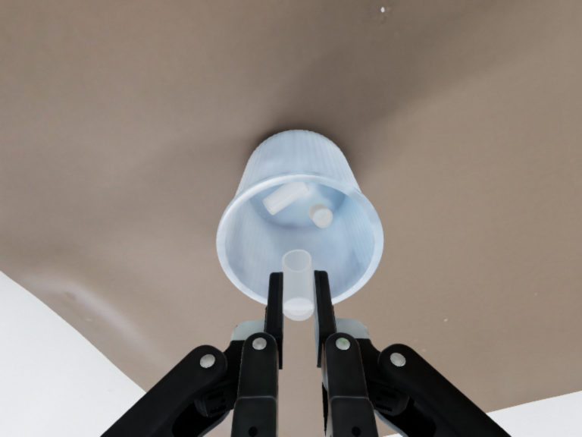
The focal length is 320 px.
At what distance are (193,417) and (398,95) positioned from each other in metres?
0.222

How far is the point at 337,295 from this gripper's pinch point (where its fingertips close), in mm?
47

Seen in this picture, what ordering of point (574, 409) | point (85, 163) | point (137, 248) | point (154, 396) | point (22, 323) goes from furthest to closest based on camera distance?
point (574, 409) > point (22, 323) > point (137, 248) > point (85, 163) > point (154, 396)

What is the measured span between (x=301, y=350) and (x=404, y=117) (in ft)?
0.874

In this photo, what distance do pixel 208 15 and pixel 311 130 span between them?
0.324 ft

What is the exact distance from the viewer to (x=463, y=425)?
0.088 m

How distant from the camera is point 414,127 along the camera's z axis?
237 millimetres

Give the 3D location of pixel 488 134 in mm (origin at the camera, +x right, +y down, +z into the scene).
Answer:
(147, -62, 240)

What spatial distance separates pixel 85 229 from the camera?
28.2 centimetres

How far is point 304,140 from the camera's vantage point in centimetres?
21.2

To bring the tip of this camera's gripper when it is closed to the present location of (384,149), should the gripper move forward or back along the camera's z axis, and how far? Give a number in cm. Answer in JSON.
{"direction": "forward", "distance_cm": 9.0}

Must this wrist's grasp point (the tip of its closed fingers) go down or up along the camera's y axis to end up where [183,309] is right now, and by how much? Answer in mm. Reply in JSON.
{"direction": "down", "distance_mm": 61}

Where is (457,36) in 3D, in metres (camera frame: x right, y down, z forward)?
(0.108, -0.118, 0.208)

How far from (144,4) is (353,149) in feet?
0.548

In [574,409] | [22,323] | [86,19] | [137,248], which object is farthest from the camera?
[574,409]

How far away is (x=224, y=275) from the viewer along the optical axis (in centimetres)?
30.7

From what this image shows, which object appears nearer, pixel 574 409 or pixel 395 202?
pixel 395 202

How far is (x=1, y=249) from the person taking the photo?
292 mm

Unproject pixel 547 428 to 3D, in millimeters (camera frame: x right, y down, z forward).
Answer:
(354, 290, 444)

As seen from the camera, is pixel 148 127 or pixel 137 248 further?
pixel 137 248

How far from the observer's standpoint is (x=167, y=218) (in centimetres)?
27.7

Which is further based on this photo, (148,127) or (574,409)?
(574,409)

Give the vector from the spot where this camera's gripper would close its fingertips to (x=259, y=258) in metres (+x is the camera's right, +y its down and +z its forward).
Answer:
(-0.025, -0.005, 0.065)

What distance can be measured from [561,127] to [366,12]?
168mm

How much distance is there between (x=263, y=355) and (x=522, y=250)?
288 millimetres

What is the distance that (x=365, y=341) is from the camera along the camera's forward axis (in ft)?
0.389

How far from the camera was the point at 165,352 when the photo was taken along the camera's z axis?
36.4 centimetres
